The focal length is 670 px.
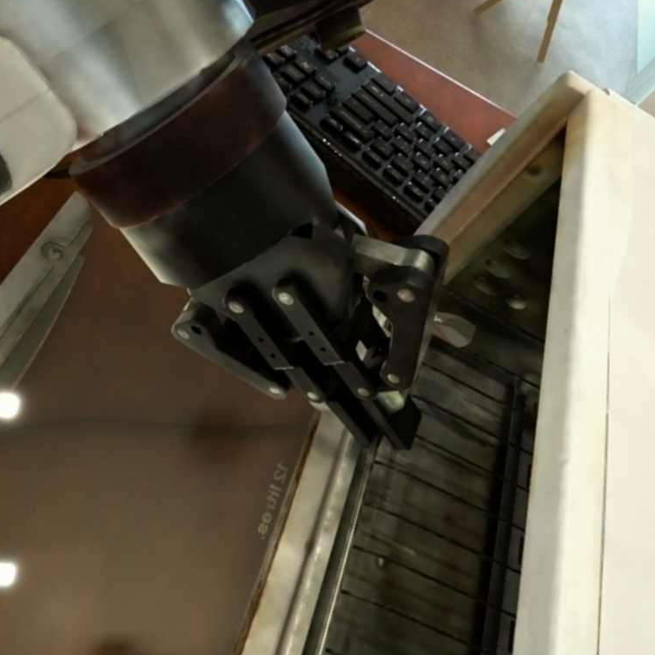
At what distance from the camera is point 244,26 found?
19.8 centimetres

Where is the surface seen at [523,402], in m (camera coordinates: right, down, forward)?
(0.116, 0.045, 0.396)

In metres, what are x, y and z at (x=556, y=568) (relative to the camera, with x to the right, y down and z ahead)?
(0.051, 0.054, 0.149)

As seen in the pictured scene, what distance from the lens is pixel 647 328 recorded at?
0.665 feet

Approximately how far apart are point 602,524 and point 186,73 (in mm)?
158

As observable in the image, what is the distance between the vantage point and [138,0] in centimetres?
17.3

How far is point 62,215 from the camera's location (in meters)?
0.328

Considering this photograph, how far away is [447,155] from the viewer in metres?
0.521

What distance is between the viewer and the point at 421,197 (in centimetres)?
47.1

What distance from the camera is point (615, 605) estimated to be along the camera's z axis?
148 millimetres

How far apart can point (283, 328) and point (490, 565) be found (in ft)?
0.591

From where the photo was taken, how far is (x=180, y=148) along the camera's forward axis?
0.196m

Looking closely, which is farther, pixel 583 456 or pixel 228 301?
pixel 228 301

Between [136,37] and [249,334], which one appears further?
[249,334]

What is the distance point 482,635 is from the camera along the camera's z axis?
0.329 m

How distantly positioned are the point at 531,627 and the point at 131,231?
0.164m

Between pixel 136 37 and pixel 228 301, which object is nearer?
pixel 136 37

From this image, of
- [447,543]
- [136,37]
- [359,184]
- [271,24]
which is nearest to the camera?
[136,37]

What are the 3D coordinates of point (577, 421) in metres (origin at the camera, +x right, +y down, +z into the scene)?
(0.064, 0.024, 0.172)

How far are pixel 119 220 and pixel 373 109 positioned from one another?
333 mm

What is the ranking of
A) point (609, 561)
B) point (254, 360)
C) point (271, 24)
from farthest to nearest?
point (254, 360) → point (271, 24) → point (609, 561)

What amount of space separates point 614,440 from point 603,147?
0.122 meters

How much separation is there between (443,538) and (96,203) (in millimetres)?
198
